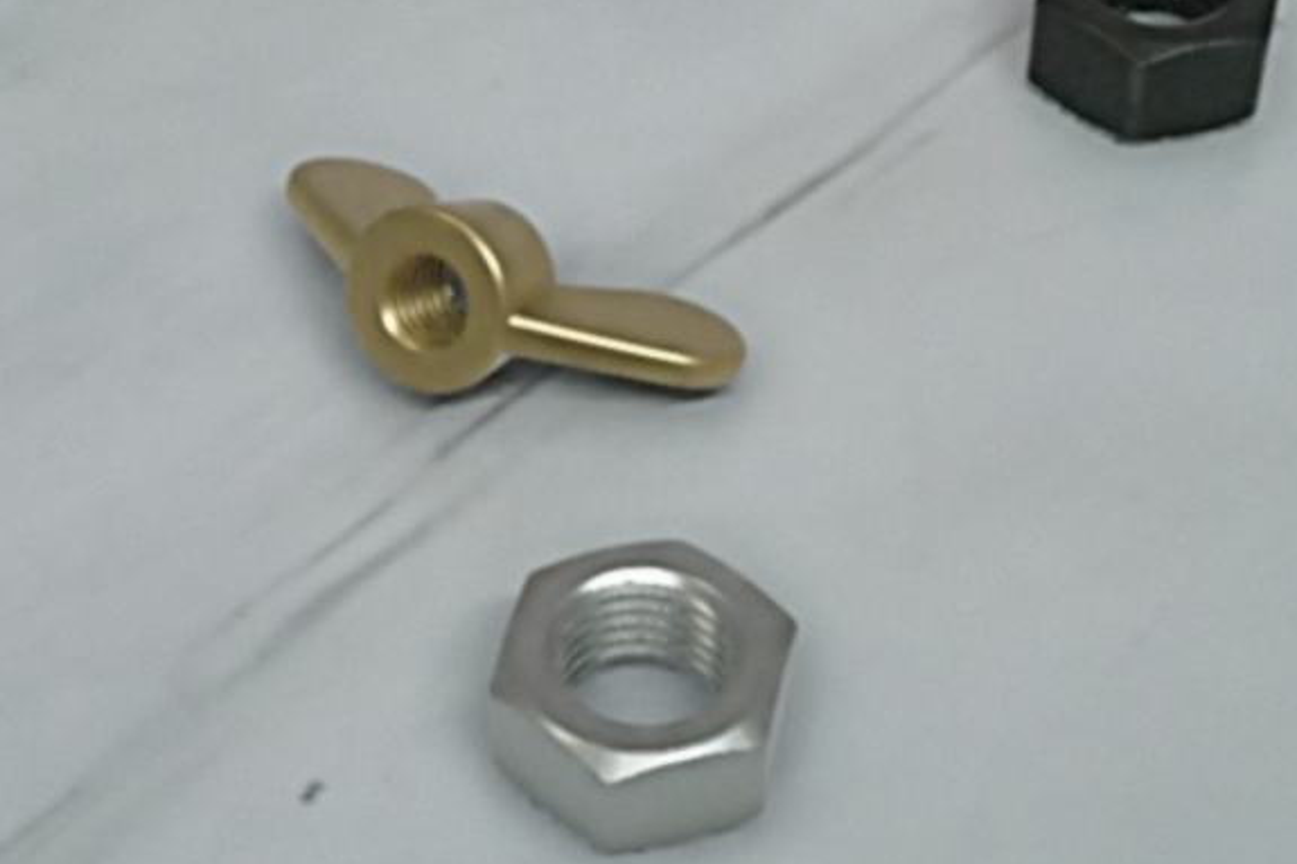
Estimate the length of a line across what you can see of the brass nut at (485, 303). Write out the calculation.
Real size ≈ 3.9 cm
Edges: (332, 255), (730, 381)
Size in pixels = √((730 - 332)² + (381 - 255)²) = 417 px
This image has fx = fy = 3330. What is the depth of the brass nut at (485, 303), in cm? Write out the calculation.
Depth = focal length × real size / size in pixels = 3330 × 3.9 / 417 = 31.1 cm
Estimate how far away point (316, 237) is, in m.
0.316
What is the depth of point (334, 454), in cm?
30.9
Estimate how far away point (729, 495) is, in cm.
30.3
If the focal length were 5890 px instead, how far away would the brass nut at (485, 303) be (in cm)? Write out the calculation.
Depth = focal length × real size / size in pixels = 5890 × 3.9 / 417 = 55.1 cm
